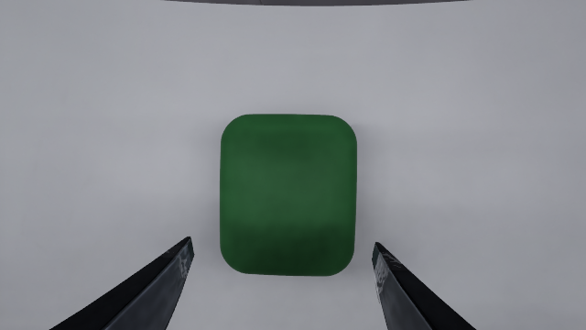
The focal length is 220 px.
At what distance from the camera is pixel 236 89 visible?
0.606 ft

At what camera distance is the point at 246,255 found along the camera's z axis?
0.422 feet

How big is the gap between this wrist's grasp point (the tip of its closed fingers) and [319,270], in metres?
0.040

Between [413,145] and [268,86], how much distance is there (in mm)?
131

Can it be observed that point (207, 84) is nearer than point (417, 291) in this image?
No

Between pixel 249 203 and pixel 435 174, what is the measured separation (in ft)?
0.509

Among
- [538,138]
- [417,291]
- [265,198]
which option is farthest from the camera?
[538,138]

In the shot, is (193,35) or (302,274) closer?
(302,274)

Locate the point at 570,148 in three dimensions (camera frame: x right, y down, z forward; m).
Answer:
(0.227, -0.013, 0.178)

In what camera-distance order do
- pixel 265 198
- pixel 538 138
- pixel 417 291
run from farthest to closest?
1. pixel 538 138
2. pixel 265 198
3. pixel 417 291

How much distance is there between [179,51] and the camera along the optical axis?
7.29 inches

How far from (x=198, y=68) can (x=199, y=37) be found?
26mm

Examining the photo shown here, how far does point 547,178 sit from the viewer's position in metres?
0.180

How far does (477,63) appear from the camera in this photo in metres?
0.179

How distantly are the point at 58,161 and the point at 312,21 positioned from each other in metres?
0.251

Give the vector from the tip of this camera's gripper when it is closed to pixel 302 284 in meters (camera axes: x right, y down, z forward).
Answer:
(0.013, 0.063, 0.083)

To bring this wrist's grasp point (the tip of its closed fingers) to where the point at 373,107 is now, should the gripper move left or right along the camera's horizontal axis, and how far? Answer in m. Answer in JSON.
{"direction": "right", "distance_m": 0.072}

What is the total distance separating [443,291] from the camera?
0.185 m

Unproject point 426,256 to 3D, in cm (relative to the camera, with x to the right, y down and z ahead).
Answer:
(11.3, 7.7, 18.4)

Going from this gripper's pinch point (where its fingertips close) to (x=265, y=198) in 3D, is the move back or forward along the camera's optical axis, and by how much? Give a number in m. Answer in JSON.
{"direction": "forward", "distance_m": 0.020}

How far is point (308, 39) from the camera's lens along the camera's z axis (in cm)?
18.2

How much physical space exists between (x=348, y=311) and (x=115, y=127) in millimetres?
255

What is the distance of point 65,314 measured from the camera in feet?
0.639

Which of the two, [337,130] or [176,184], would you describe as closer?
[337,130]

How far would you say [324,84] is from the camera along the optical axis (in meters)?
0.183

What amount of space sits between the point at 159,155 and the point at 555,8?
347 mm

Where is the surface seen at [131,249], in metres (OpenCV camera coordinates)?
(-0.142, 0.074, 0.191)
